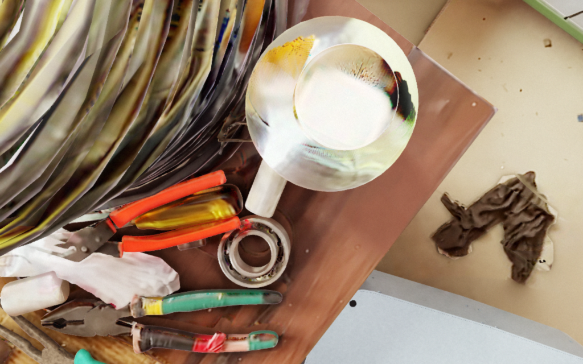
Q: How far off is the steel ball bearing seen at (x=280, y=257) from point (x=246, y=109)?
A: ~18.9 cm
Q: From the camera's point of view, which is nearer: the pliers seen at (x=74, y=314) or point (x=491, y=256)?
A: the pliers seen at (x=74, y=314)
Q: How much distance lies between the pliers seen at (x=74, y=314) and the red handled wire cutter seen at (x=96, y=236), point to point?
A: ~7.3 cm
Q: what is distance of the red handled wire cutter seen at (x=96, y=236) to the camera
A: ~36.5 cm
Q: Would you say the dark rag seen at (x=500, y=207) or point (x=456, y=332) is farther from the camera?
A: the dark rag seen at (x=500, y=207)
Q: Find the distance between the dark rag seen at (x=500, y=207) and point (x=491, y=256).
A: ~12.8 cm
